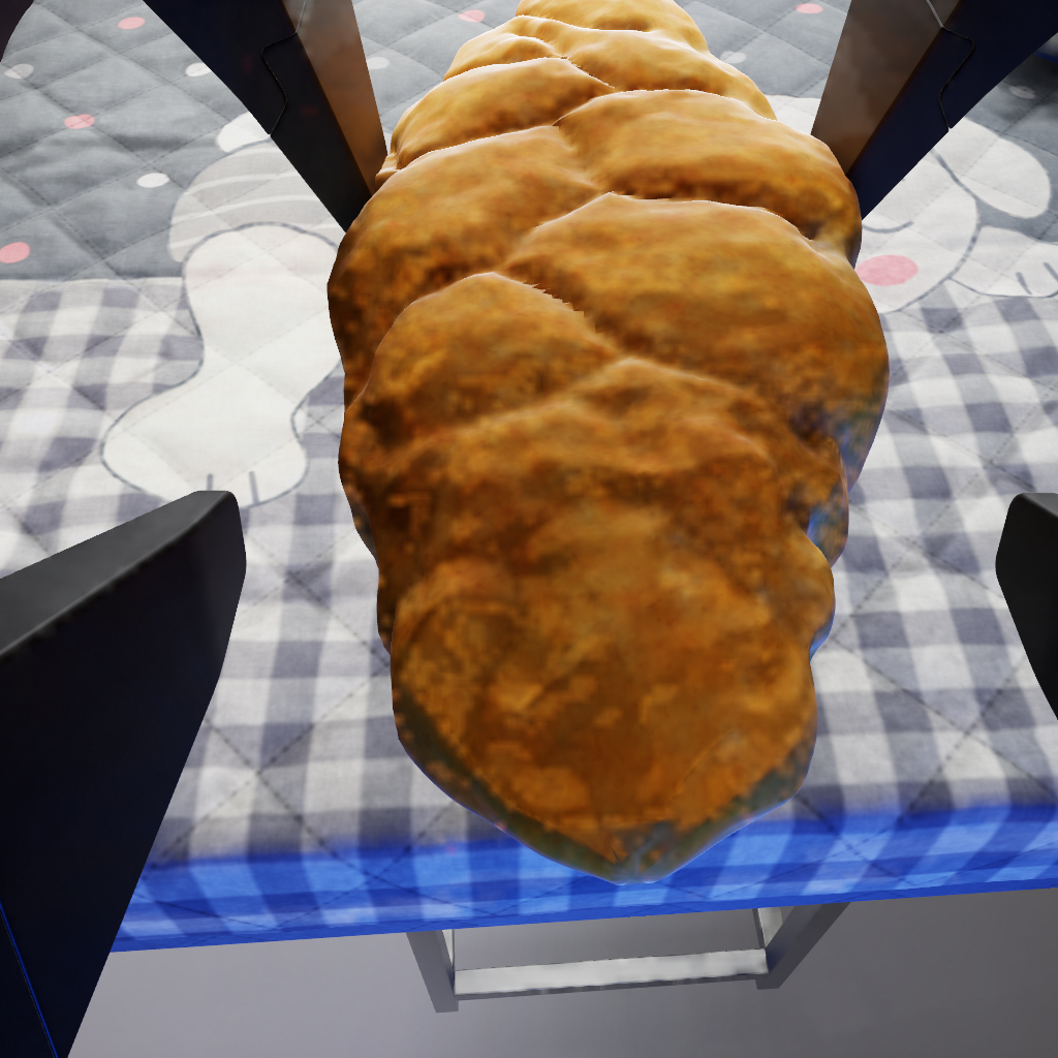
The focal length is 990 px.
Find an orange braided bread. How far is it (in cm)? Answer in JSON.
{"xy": [586, 199], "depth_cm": 14.9}
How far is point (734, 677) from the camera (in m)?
0.098
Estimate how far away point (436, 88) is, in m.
0.173
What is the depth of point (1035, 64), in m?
0.356
